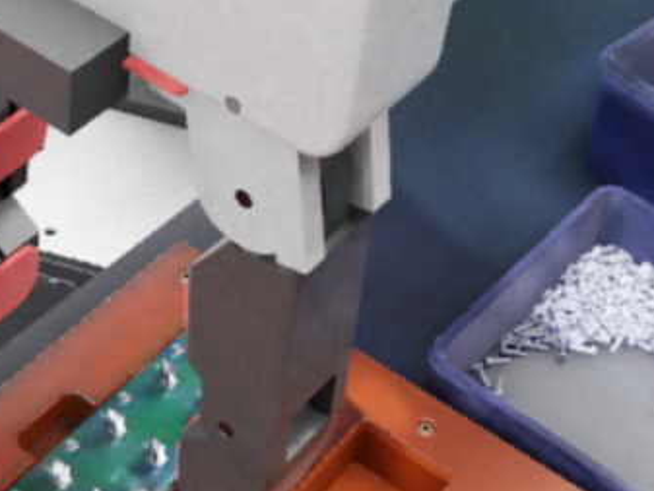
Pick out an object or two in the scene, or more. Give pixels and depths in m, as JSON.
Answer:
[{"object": "shallow screw tray", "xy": [623, 462], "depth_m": 0.676}]

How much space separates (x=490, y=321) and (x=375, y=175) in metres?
0.257

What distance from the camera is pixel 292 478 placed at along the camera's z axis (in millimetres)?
531

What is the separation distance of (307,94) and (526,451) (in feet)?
0.985

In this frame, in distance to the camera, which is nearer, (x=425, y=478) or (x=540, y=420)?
(x=425, y=478)

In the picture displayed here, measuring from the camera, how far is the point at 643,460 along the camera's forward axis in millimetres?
678

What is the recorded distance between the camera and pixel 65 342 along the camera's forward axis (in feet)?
2.100

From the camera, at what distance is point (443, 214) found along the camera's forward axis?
0.773 meters

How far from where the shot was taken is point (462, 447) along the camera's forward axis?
0.631 metres

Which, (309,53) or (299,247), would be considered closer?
(309,53)

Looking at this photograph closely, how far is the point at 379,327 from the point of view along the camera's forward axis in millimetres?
716

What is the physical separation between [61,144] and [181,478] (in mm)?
784

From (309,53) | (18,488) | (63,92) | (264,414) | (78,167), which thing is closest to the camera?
(309,53)

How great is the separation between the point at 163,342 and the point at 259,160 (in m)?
0.241

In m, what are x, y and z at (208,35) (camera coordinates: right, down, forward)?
(-0.030, -0.052, 0.401)

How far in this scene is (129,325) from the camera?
0.651 m

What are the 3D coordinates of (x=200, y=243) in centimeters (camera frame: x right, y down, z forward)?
(-5.8, -0.1, 73.7)

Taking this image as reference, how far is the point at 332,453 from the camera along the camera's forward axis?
2.040 feet
